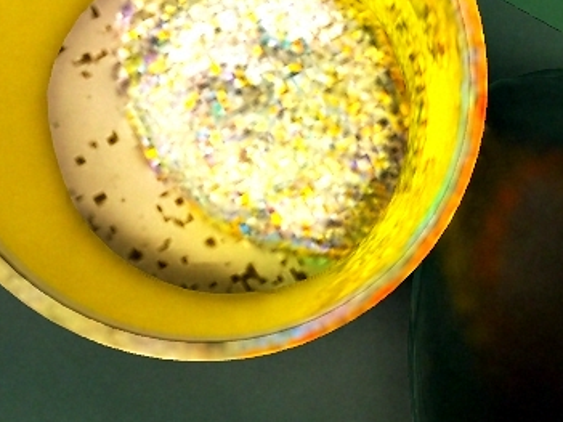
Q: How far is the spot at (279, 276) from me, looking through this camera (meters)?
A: 0.096 m.
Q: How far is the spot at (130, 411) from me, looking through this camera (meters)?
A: 0.110 m.
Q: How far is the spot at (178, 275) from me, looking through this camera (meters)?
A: 0.096 m.
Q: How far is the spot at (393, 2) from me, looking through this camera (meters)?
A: 0.085 m.
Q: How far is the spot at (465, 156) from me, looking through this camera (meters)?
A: 0.064 m.
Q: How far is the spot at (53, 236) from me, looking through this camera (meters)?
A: 0.081 m.
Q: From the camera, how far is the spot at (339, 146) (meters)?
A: 0.094 m.
